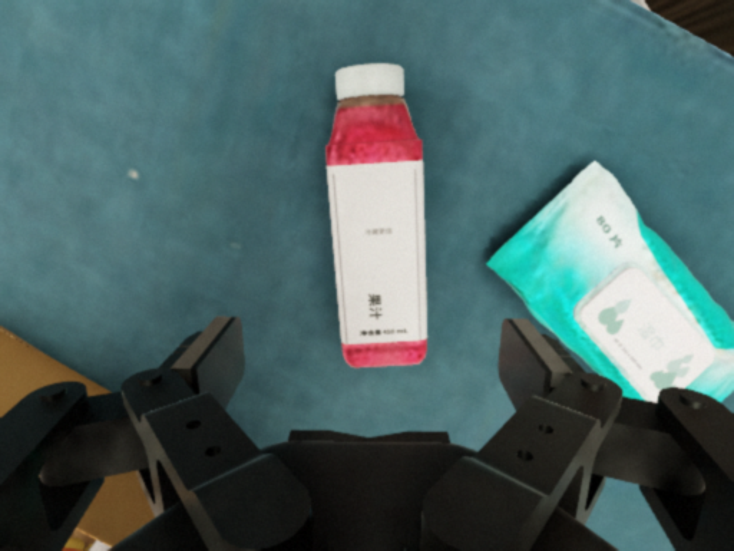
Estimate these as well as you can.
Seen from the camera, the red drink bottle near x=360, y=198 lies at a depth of 25.1 centimeters.
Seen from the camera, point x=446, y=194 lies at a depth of 30.9 centimeters.
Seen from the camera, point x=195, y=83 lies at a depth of 28.9 centimeters.
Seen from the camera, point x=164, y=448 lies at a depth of 7.2 centimeters.
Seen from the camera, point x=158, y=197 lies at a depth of 31.0 centimeters.
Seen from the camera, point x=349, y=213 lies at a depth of 25.4 centimeters.
